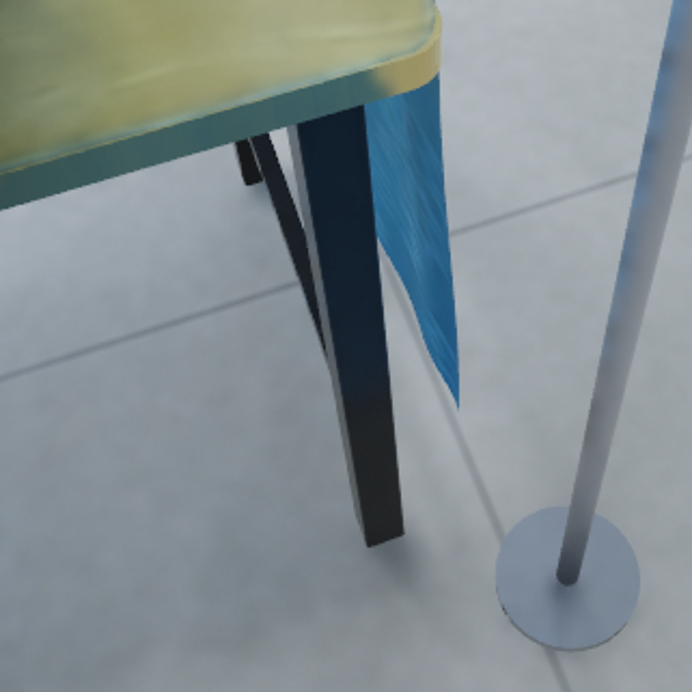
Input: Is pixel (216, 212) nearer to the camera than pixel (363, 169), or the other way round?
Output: Between pixel (363, 169) and pixel (216, 212), the one more in the foreground is pixel (363, 169).
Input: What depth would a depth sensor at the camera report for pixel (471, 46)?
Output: The depth of pixel (471, 46) is 1.56 m.
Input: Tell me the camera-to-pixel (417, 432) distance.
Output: Pixel (417, 432) appears at a camera distance of 1.31 m.
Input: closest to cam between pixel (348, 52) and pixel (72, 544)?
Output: Comparing how far pixel (348, 52) and pixel (72, 544) are from the camera, the nearer is pixel (348, 52).
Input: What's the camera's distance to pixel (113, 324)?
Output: Pixel (113, 324) has a depth from the camera of 1.40 m.
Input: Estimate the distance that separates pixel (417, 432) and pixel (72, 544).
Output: Pixel (72, 544) lies at a distance from pixel (417, 432) of about 0.36 m.
